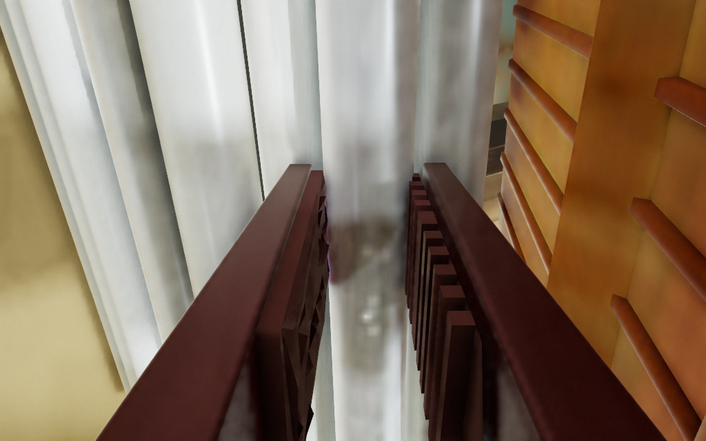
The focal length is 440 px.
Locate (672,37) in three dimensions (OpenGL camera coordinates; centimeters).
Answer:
(5.1, 2.9, -7.1)

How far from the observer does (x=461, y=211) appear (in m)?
0.055

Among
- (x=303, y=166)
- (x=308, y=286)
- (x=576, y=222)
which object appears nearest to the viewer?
(x=308, y=286)

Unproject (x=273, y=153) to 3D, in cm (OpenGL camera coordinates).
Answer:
(-1.4, 1.2, -7.5)

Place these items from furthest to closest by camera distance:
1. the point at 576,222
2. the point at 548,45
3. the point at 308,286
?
1. the point at 548,45
2. the point at 576,222
3. the point at 308,286

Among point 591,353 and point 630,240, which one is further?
point 630,240

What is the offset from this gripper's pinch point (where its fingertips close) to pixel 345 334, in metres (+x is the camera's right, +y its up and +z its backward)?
(-0.004, -0.020, -0.001)

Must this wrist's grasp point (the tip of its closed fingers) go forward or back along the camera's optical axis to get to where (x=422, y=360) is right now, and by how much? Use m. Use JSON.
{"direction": "back", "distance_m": 0.024}

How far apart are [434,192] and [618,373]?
0.065 meters

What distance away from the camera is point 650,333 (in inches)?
3.18

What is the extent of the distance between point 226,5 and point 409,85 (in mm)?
29

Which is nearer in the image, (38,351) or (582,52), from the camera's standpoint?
(582,52)

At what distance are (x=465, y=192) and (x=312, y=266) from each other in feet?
0.077

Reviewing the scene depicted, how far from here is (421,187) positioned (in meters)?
0.067

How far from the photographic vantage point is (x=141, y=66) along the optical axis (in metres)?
0.069

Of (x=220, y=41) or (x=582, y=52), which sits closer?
(x=220, y=41)

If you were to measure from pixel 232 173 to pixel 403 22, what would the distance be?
0.034 metres

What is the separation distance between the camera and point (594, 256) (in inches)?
3.67

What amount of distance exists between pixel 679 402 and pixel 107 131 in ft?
0.344

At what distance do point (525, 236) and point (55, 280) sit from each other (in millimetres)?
151

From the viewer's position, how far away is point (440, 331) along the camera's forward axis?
0.137 ft

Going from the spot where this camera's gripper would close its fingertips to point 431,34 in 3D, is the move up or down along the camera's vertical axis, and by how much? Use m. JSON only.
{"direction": "up", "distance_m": 0.030}

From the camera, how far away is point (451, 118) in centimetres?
7.2

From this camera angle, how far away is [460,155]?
74 mm

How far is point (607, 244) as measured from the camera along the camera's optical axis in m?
0.090

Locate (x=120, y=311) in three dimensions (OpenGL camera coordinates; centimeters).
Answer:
(-5.1, -2.0, -9.7)

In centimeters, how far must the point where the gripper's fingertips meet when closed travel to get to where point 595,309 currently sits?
5.7
